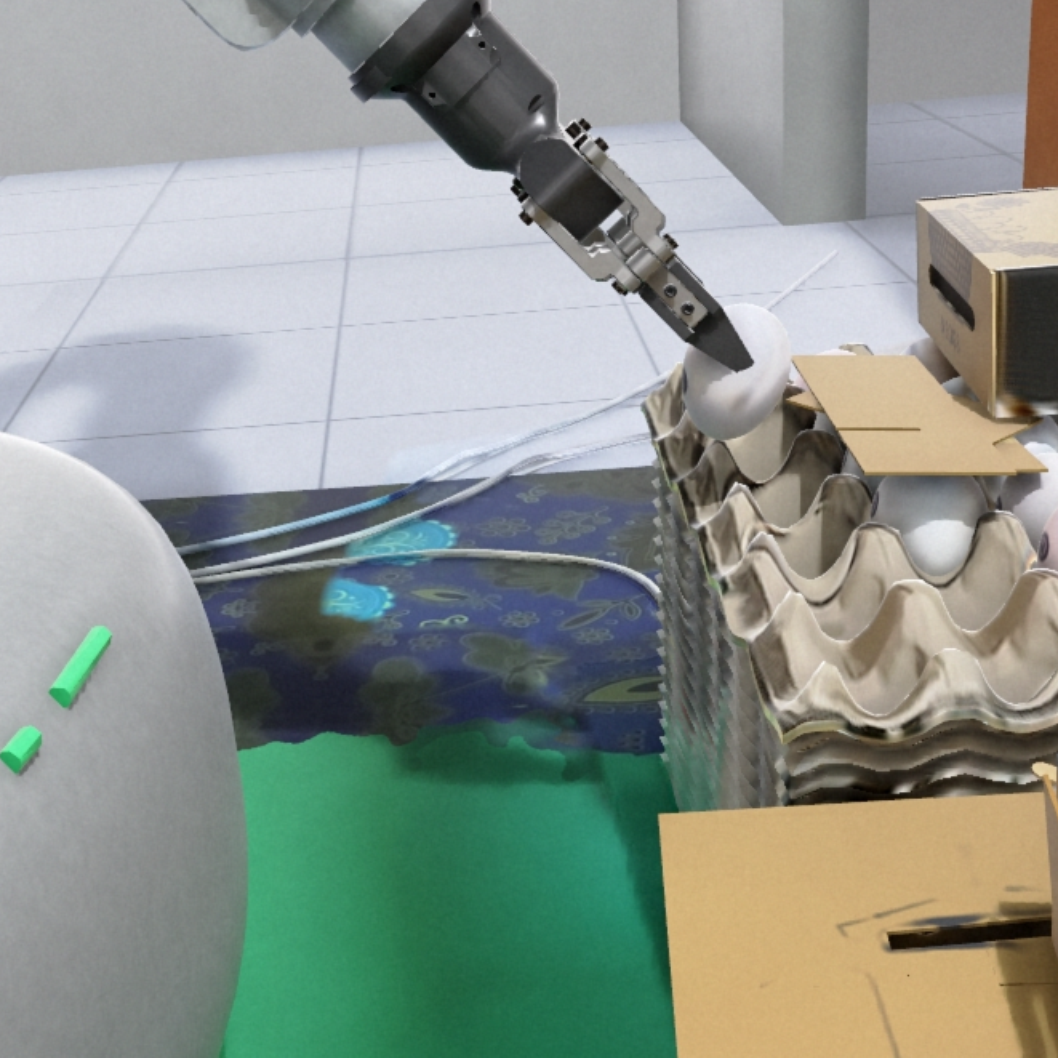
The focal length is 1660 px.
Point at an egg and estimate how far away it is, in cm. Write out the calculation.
Location: (725, 412)
Endpoints: (691, 419), (781, 325)
Span in pixels = √((781 - 691)² + (419 - 325)²) = 130 px
True span ≈ 5.4 cm
Distance = focal length × true span / span in pixels = 1660 × 5.4 / 130 = 69.0 cm
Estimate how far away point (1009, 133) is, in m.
2.450
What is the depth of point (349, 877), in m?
0.820
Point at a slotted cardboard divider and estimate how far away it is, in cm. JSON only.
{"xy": [885, 413], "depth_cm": 68.2}
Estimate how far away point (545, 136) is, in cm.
64.0
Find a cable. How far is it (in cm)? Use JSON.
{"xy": [645, 583], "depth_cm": 109.4}
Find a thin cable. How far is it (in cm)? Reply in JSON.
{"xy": [389, 496], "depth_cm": 127.3}
